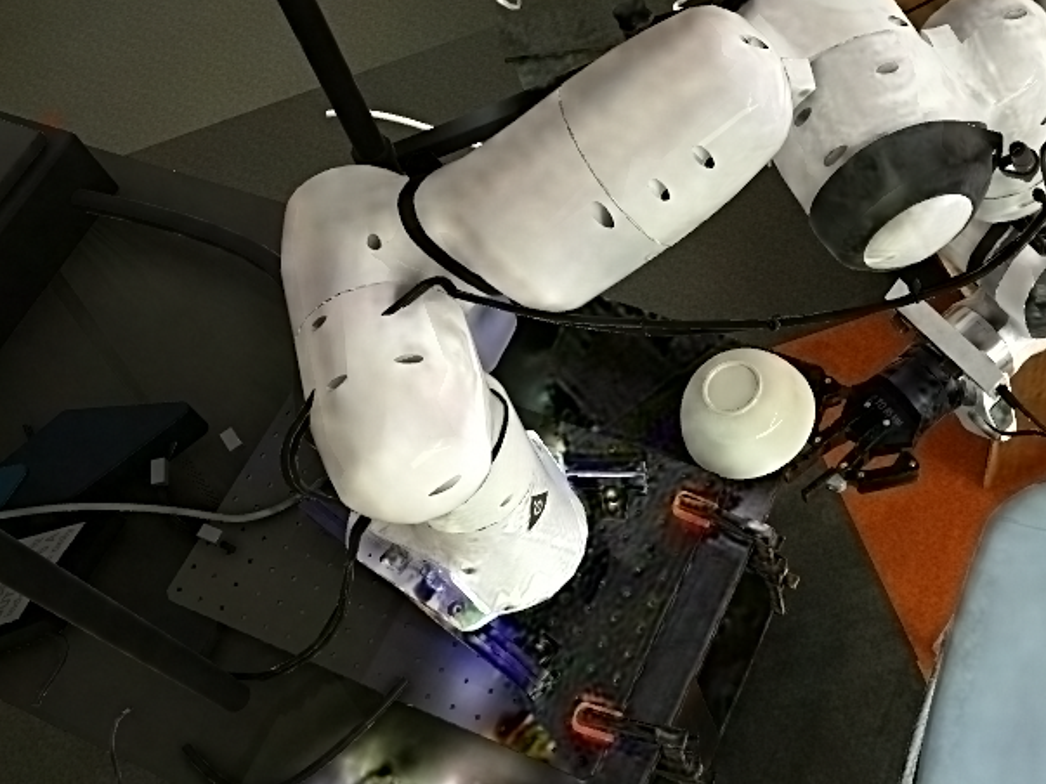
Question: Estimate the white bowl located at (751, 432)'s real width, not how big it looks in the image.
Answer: 5.0 inches

